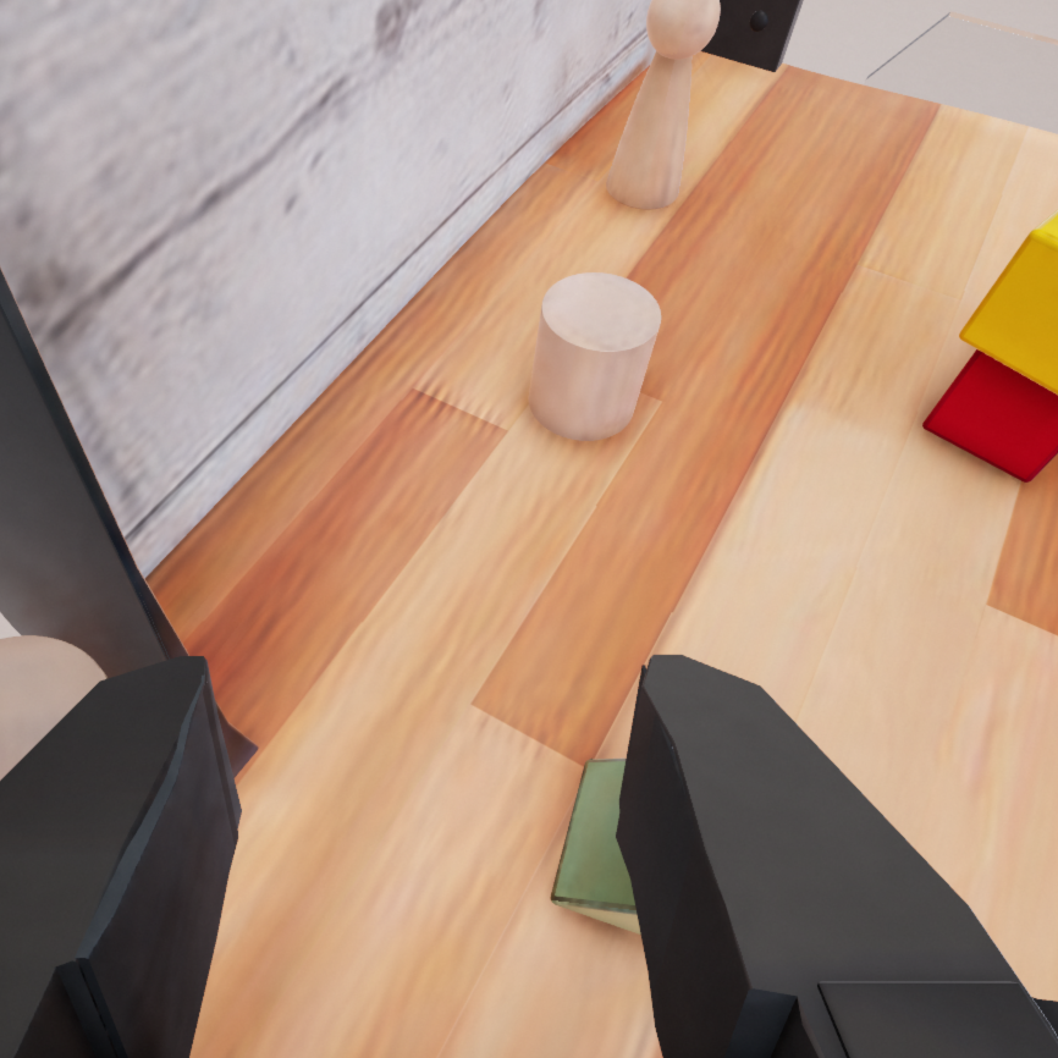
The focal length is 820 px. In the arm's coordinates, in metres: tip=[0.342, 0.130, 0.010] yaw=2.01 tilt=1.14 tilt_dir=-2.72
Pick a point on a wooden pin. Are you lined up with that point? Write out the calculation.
Wooden pin: pixel (663, 100)
Going straight down, the gripper lands at: (427, 891)
Offset right in the image ≈ 0.070 m
Offset up in the image ≈ 0.220 m
Image right, in the arm's axes = (cos(yaw), sin(yaw)) = (cos(2.01), sin(2.01)) = (-0.425, 0.905)
Image up, in the arm's axes = (-sin(yaw), cos(yaw)) = (-0.905, -0.425)
Move = offset right × image right + offset up × image up = 0.070 × (-0.425, 0.905) + 0.220 × (-0.905, -0.425) = (-0.229, -0.030) m
Goal = tip + move = (0.342, 0.130) + (-0.229, -0.030) = (0.113, 0.100) m
Length of the move = √((-0.229)² + (-0.030)²) = 0.231 m
Lined up (within 0.02 m)? 0.231 ≥ 0.02, so no
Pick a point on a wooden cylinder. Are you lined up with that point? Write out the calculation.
Wooden cylinder: pixel (582, 323)
Going straight down, the gripper lands at: (427, 891)
Offset right in the image ≈ 0.037 m
Offset up in the image ≈ 0.123 m
Image right, in the arm's axes = (cos(yaw), sin(yaw)) = (cos(2.01), sin(2.01)) = (-0.425, 0.905)
Image up, in the arm's axes = (-sin(yaw), cos(yaw)) = (-0.905, -0.425)
Move = offset right × image right + offset up × image up = 0.037 × (-0.425, 0.905) + 0.123 × (-0.905, -0.425) = (-0.127, -0.019) m
Goal = tip + move = (0.342, 0.130) + (-0.127, -0.019) = (0.215, 0.111) m
Length of the move = √((-0.127)² + (-0.019)²) = 0.128 m
Lined up (within 0.02 m)? 0.128 ≥ 0.02, so no
